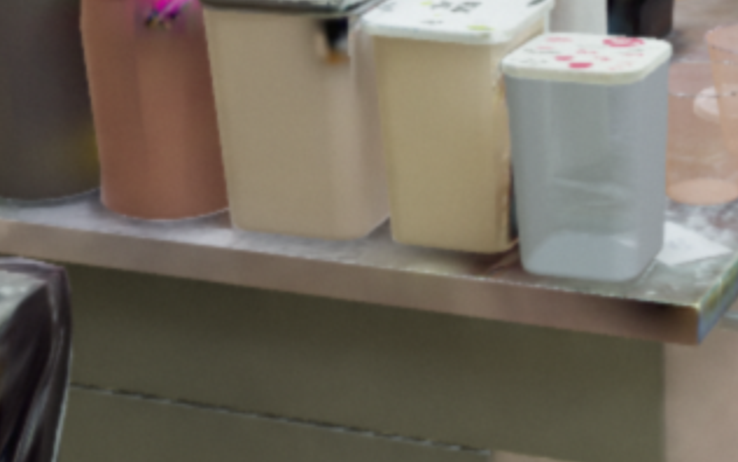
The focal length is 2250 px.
the beige lidded box seen at (330, 143) camera range (feet) = 5.6
the red print lidded box seen at (594, 222) depth estimate (feet) = 5.3
the surface at (251, 190) depth (feet) = 5.7
the surface at (412, 87) distance from viewpoint (feet) = 5.4
depth to the surface at (227, 339) (feet) = 5.9
the surface at (101, 278) camera range (feet) = 6.0
